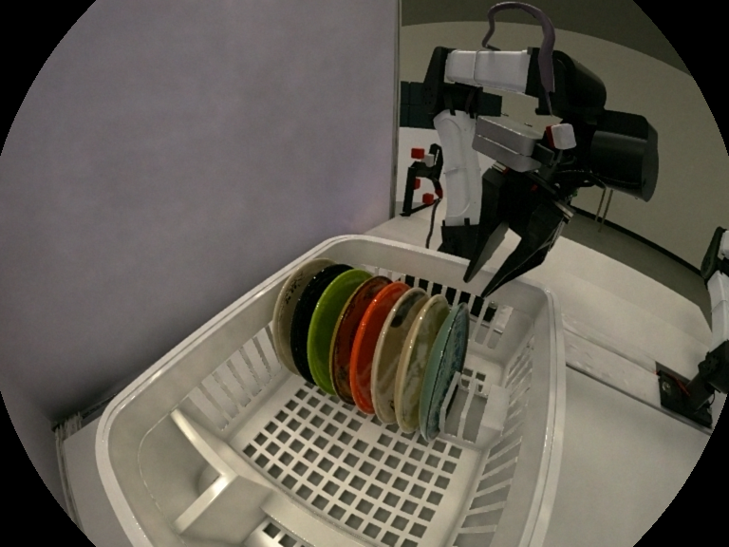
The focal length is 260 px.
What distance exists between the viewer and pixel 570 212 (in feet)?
0.502

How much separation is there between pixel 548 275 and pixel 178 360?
720 mm

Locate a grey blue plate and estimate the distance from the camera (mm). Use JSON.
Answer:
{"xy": [455, 342], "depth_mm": 302}

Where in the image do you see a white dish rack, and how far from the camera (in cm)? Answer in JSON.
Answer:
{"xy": [151, 424], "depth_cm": 15.6}

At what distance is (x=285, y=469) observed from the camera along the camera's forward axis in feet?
0.729

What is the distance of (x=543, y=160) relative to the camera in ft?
0.401

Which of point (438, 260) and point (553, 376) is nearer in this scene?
point (553, 376)

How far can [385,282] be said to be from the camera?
0.304 metres

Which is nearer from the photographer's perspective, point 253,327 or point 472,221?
point 253,327

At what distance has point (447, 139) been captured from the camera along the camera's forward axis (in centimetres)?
38.3

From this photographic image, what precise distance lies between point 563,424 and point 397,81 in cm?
81.8

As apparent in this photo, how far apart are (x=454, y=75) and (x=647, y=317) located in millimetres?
728

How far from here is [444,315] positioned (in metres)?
0.306

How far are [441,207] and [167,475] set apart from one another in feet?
3.230

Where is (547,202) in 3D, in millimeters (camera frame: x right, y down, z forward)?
(135, -52, 158)

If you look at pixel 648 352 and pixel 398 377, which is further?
pixel 648 352

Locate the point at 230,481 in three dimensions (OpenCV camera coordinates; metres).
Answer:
(-0.101, 0.157, 0.137)

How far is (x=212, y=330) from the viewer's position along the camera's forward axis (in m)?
0.217

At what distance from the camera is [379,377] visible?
247mm
